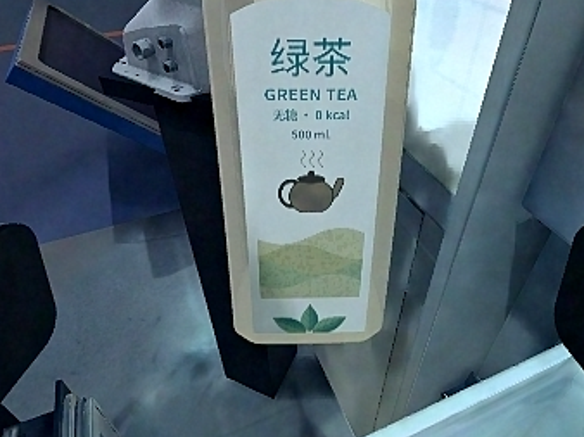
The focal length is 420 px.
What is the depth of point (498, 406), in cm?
32.9
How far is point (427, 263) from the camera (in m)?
0.430
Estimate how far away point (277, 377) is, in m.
1.016
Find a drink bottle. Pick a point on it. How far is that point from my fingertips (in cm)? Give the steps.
Where the fingertips would meet: pixel (304, 255), depth ≈ 7.4 cm
Drink bottle: pixel (285, 78), depth ≈ 11.1 cm
Ahead = object depth − fingertip depth = 11.1 − 7.4 = 3.7 cm
Right of the fingertips ≈ -0.5 cm
Down from the fingertips ≈ -4.2 cm
Straight-line distance = √(ahead² + right² + down²) = √(3.7² + (-0.5)² + (-4.2)²) = 5.6 cm
